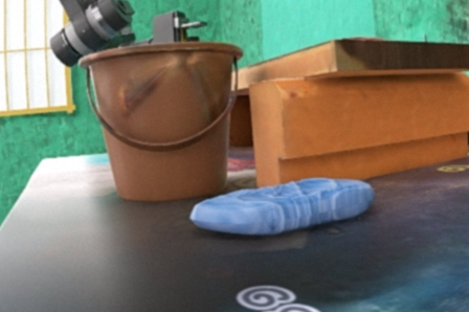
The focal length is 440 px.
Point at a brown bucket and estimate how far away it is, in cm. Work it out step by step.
Pixel: (149, 138)
Endpoints: (159, 43), (173, 200)
Size in pixels = √((173 − 159)² + (200 − 43)²) = 158 px
True size ≈ 14.6 cm
Distance = focal length × true size ÷ size in pixels = 440 × 14.6 ÷ 158 = 40.7 cm
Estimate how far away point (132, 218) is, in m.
0.342
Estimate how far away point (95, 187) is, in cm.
49.9
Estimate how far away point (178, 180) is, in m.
0.400
